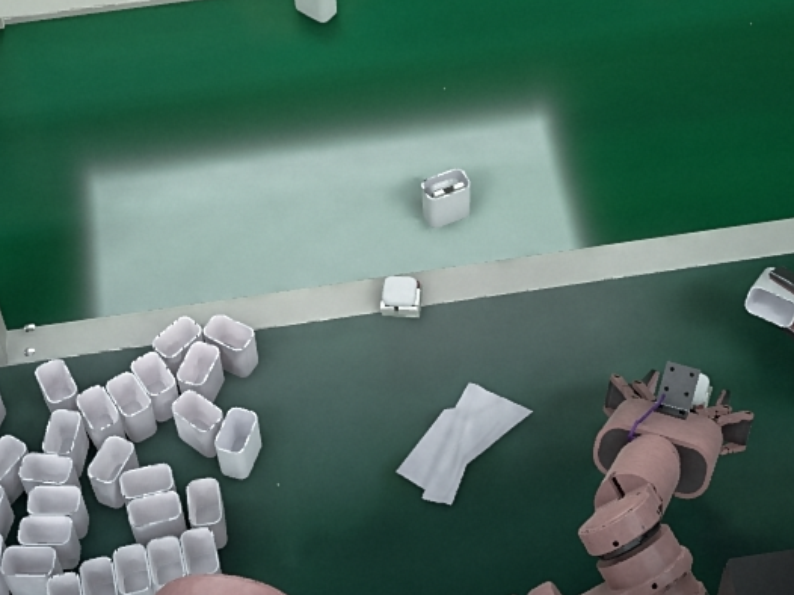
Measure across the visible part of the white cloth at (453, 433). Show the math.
Actual size ≈ 4.9 cm
Opposite edges: (437, 419), (478, 455)
Size in the image = √((478 − 437)² + (455 − 419)²) = 55 px
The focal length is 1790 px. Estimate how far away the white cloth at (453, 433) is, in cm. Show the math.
Depth = focal length × actual size ÷ size in the image = 1790 × 4.9 ÷ 55 = 159.5 cm
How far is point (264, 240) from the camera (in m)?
1.721
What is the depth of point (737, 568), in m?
0.912
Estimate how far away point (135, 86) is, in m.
1.853
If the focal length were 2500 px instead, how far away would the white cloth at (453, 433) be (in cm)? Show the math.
Depth = focal length × actual size ÷ size in the image = 2500 × 4.9 ÷ 55 = 222.7 cm
